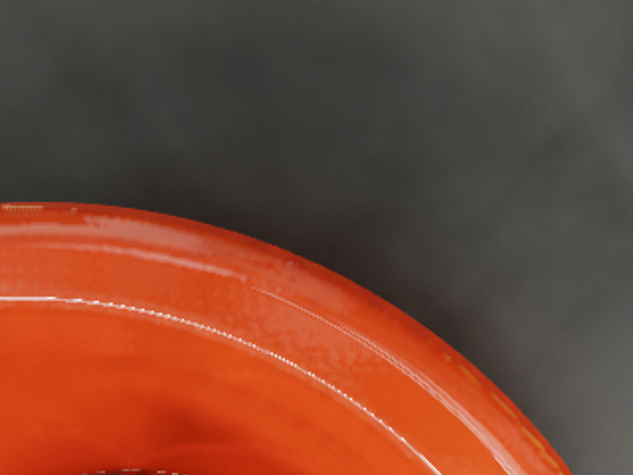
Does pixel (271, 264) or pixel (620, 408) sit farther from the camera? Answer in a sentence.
Pixel (620, 408) is the farther one.
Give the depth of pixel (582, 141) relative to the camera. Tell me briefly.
Looks like 25.5 centimetres.
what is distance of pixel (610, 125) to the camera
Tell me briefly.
Depth: 25.5 centimetres.
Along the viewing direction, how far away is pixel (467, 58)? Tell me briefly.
25.8 centimetres or so.
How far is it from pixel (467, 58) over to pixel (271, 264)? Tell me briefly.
About 6.6 centimetres.
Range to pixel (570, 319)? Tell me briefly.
25.4 centimetres, roughly.
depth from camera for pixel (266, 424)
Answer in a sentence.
I'd estimate 23.0 centimetres.
